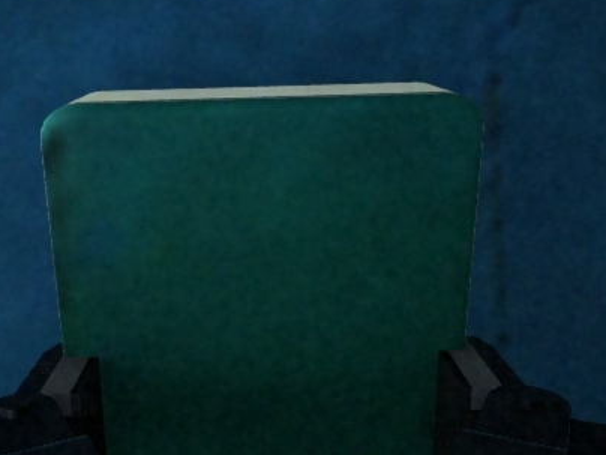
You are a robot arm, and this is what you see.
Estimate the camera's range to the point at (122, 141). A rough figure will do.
12 cm
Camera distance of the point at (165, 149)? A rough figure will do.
12 cm
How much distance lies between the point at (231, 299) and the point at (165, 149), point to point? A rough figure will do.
3 cm
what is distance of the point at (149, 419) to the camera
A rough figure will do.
13 cm
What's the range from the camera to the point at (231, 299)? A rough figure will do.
13 cm
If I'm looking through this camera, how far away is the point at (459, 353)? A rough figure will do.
13 cm
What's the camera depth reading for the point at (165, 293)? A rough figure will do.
13 cm
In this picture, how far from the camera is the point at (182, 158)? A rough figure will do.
12 cm
